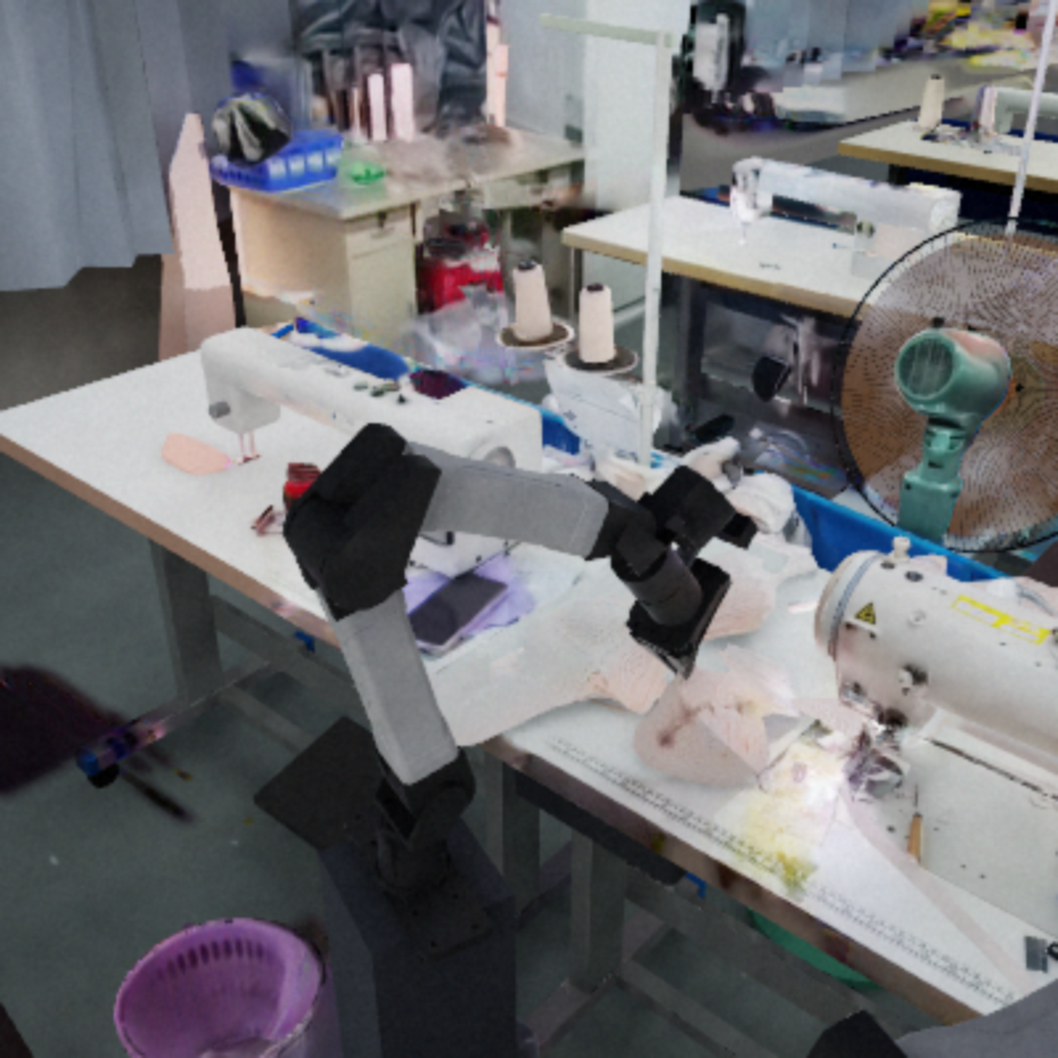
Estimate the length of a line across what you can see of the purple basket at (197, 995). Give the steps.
Real span: about 26.9 cm
Edges: (121, 987), (322, 987)
Span in the image = 322 - 121 = 201 px
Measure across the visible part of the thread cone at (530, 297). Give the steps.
Real span: about 11.3 cm
Edges: (524, 262), (537, 338)
Span in the image = sqrt((537 - 524)^2 + (338 - 262)^2) = 77 px
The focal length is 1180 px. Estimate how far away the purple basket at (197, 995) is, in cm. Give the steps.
Depth = focal length * real span / span in the image = 1180 * 26.9 / 201 = 157.9 cm
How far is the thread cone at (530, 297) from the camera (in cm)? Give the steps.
Depth = focal length * real span / span in the image = 1180 * 11.3 / 77 = 173.2 cm
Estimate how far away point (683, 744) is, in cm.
123.2
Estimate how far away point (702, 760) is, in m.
1.226
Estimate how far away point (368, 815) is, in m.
1.168
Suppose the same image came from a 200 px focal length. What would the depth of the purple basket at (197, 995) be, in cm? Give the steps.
Depth = focal length * real span / span in the image = 200 * 26.9 / 201 = 26.8 cm
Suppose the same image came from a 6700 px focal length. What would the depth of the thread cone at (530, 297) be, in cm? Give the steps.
Depth = focal length * real span / span in the image = 6700 * 11.3 / 77 = 983.2 cm
